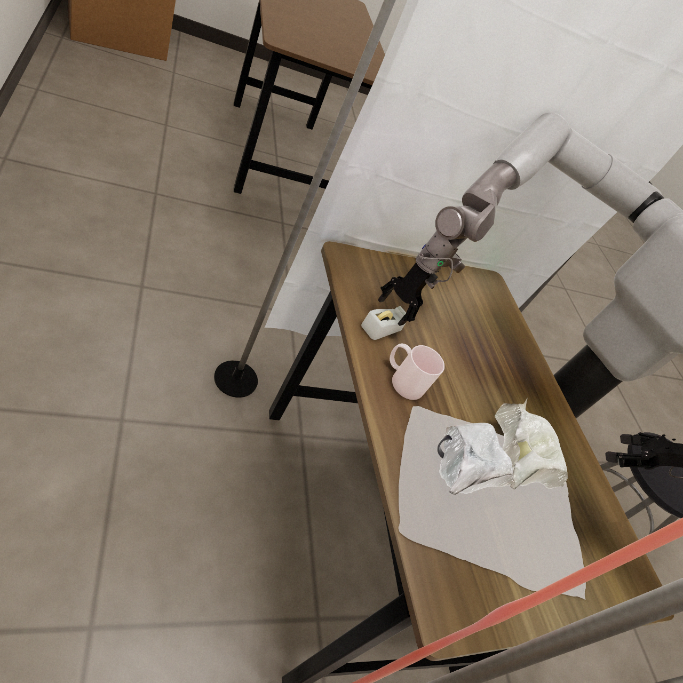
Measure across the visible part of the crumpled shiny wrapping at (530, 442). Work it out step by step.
Actual size: about 17.3 cm
Edge pixels: (522, 403), (539, 482)
Apparent size = sqrt((539 - 522)^2 + (482 - 403)^2) = 81 px
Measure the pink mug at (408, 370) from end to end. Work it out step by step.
Actual size: about 11.8 cm
Edge pixels: (394, 387), (429, 347)
Apparent size = sqrt((429 - 394)^2 + (387 - 347)^2) = 53 px
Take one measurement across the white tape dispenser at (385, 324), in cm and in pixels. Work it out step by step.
Actual size: about 6.8 cm
Edge pixels: (379, 308), (389, 334)
Apparent size = sqrt((389 - 379)^2 + (334 - 308)^2) = 28 px
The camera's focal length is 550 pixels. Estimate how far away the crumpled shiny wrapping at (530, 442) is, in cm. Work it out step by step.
Depth = focal length * actual size / apparent size = 550 * 17.3 / 81 = 117.5 cm
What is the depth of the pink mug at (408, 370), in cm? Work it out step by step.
Depth = focal length * actual size / apparent size = 550 * 11.8 / 53 = 122.5 cm
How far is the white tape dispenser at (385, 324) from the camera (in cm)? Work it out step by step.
Depth = focal length * actual size / apparent size = 550 * 6.8 / 28 = 133.6 cm
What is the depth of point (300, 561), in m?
1.660
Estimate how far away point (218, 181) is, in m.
2.726
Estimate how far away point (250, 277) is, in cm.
237.1
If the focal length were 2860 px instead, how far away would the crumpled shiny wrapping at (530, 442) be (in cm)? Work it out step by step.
Depth = focal length * actual size / apparent size = 2860 * 17.3 / 81 = 610.8 cm
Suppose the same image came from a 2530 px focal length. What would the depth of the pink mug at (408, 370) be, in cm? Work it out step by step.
Depth = focal length * actual size / apparent size = 2530 * 11.8 / 53 = 563.3 cm
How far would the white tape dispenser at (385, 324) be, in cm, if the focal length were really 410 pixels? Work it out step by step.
Depth = focal length * actual size / apparent size = 410 * 6.8 / 28 = 99.6 cm
